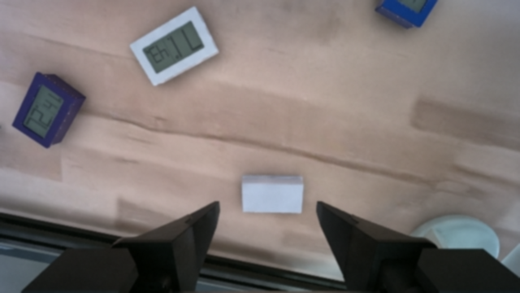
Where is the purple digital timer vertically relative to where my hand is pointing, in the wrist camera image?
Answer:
I'd say 2.8 in up.
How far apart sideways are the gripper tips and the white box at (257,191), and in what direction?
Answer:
Roughly 0.3 in left for the white box at (257,191).
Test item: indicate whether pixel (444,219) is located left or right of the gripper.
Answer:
Pretty sure it's right.
